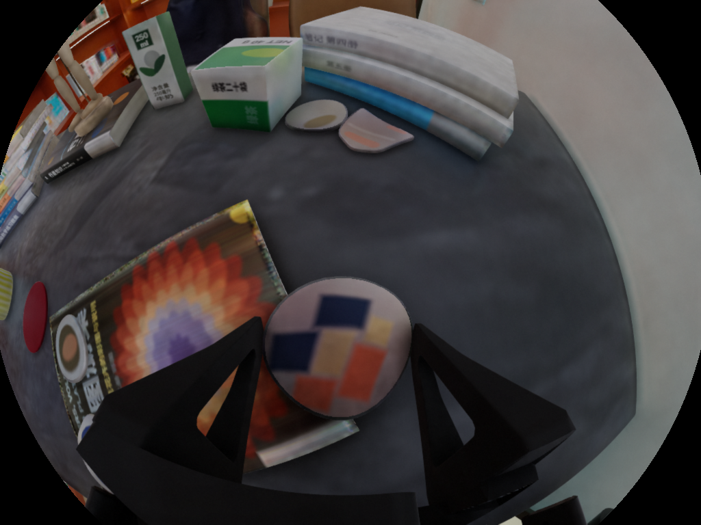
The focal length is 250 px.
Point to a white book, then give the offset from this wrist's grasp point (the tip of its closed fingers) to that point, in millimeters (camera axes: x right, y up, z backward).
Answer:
(437,62), offset (86, 215, -58)

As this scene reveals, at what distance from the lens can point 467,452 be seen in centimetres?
5.0

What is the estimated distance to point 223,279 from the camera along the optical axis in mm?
137

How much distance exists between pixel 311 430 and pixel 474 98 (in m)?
0.293

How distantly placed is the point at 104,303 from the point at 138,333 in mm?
48

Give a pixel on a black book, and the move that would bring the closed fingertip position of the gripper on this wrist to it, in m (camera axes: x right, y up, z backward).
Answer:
[116,129], offset (-0.296, 0.203, -0.076)

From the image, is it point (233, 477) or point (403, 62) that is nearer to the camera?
point (233, 477)

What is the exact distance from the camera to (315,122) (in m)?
0.214

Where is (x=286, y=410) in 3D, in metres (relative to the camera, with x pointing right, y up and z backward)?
(-0.035, -0.081, -0.116)

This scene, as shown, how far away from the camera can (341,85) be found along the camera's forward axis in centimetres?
23.1

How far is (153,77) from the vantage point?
18.0 cm

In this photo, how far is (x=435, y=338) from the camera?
0.291ft

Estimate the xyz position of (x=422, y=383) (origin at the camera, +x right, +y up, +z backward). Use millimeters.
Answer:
(30, -50, -91)

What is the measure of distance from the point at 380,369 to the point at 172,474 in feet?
0.302

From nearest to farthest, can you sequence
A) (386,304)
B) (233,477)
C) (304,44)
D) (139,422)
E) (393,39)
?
(139,422) < (233,477) < (386,304) < (393,39) < (304,44)

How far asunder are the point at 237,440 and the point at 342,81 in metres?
0.312

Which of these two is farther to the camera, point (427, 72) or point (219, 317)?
point (427, 72)

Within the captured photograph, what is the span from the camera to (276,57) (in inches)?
5.78

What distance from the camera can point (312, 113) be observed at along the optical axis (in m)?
0.219
